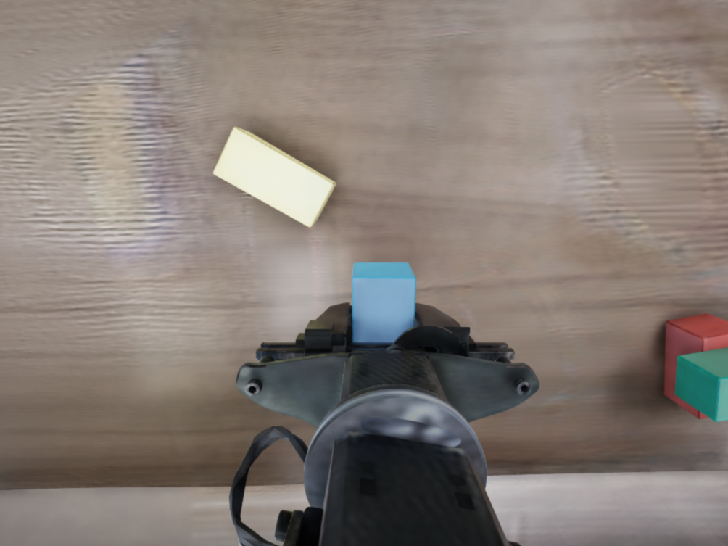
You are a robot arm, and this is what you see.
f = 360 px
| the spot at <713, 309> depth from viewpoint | 26 centimetres. |
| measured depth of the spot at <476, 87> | 22 centimetres. |
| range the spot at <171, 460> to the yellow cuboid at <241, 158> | 24 centimetres. |
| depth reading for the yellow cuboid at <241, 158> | 20 centimetres. |
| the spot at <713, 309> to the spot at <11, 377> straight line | 50 centimetres. |
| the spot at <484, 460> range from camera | 8 centimetres. |
